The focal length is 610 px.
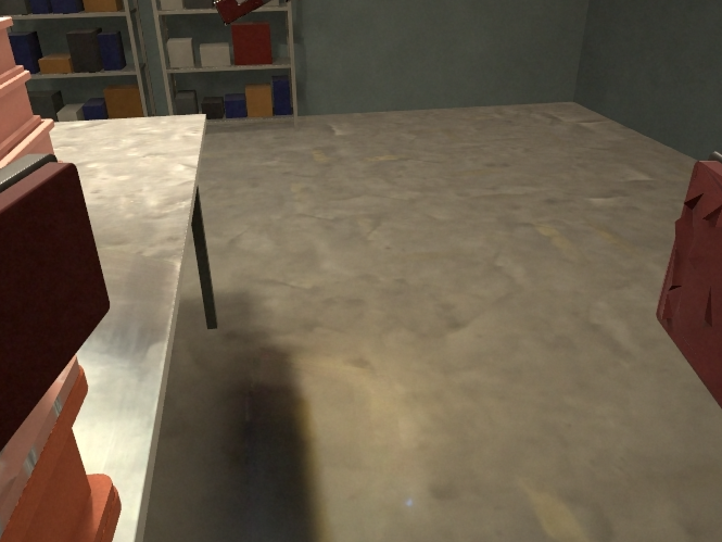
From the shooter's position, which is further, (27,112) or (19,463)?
(27,112)

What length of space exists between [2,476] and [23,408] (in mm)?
315

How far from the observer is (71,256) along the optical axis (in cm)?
7.3

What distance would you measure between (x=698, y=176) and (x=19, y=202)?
0.07m

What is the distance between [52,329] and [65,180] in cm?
1.8

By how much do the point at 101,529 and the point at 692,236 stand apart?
478mm

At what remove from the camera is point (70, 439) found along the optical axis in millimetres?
430

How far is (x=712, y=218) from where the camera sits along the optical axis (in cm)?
6.7

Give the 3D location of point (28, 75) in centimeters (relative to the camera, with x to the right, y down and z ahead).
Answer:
(-81.9, -48.1, 149.4)

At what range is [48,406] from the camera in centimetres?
37.1

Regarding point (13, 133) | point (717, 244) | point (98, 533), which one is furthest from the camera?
point (13, 133)

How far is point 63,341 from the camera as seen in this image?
0.07 meters

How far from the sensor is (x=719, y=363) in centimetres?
6.5

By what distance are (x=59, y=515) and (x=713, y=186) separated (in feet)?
1.47

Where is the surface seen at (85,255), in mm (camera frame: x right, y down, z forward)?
(-35, -2, 77)

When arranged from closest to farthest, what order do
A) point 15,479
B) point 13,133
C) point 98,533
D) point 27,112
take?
point 15,479
point 98,533
point 13,133
point 27,112

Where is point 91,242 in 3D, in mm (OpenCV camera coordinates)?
(-35, -4, 79)

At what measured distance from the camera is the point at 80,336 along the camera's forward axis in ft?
0.25

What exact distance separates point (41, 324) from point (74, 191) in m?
0.02

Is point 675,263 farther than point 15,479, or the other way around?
point 15,479

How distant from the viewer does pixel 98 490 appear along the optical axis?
0.47 metres

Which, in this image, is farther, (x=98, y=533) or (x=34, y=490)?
(x=98, y=533)

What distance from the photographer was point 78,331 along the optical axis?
75 mm
